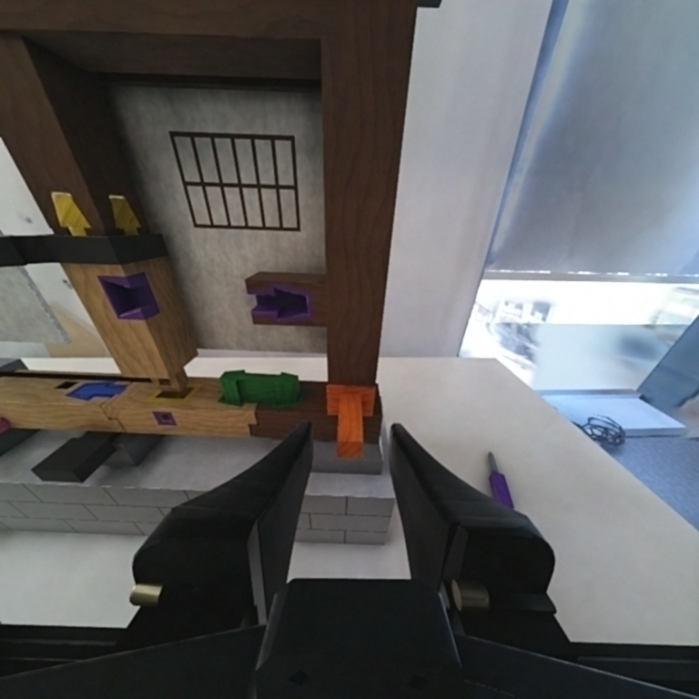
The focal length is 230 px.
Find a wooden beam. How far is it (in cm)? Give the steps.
Pixel: (203, 407)
Edge pixels: (105, 402), (257, 408)
Span in the image = √((257 − 105)² + (408 − 402)²) = 152 px
True span ≈ 10.4 cm
Distance from the camera = focal length × true span / span in the image = 230 × 10.4 / 152 = 15.7 cm
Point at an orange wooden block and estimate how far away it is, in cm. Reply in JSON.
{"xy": [348, 444], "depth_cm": 11.5}
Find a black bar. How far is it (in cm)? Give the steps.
Pixel: (18, 247)
Edge pixels: (84, 235), (84, 263)
Span in the image = 263 − 235 = 28 px
True span ≈ 1.3 cm
Distance from the camera = focal length × true span / span in the image = 230 × 1.3 / 28 = 10.7 cm
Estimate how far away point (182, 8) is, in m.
0.07
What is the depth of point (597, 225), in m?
0.70
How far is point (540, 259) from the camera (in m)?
0.75
